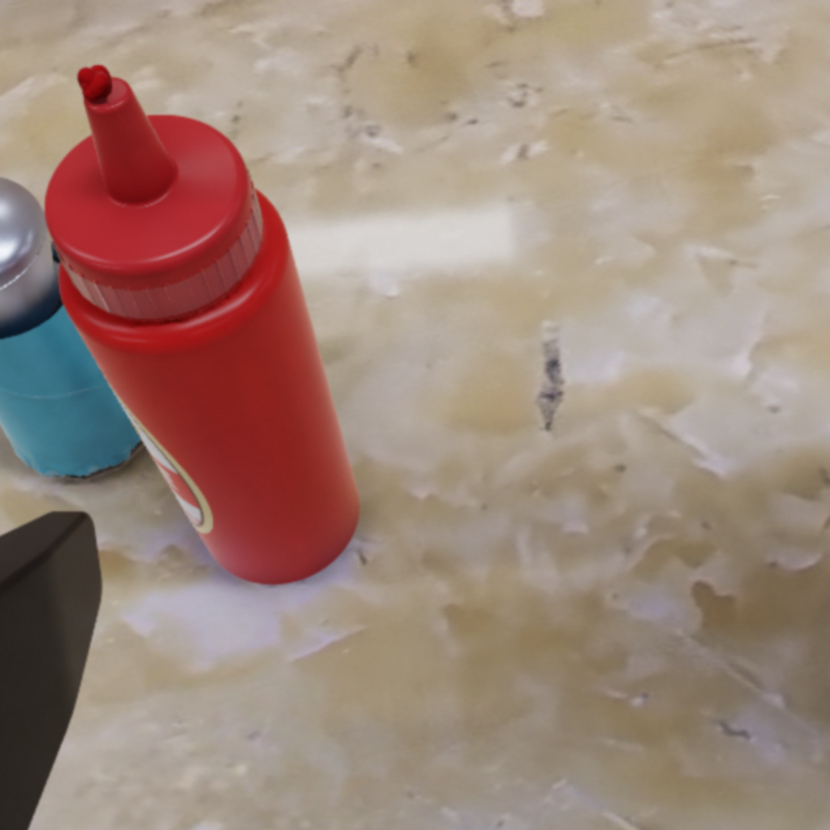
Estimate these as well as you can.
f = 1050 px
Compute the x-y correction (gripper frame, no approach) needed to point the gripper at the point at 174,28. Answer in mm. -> In the gripper's frame, pointing the fingers straight at the point at 174,28 calls for a shift of 98 millimeters to the left and 37 millimeters up.
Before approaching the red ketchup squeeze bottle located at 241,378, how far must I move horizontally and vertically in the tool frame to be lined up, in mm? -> Move 42 millimeters to the left and 17 millimeters down.
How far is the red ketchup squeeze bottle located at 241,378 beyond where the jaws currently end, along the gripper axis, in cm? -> 10 centimeters or so.
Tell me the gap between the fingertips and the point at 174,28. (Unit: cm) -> It's 37 centimeters.
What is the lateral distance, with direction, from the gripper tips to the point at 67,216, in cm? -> Approximately 7 centimeters to the left.
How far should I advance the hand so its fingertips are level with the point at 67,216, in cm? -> Roughly 9 centimeters ahead of the tips.
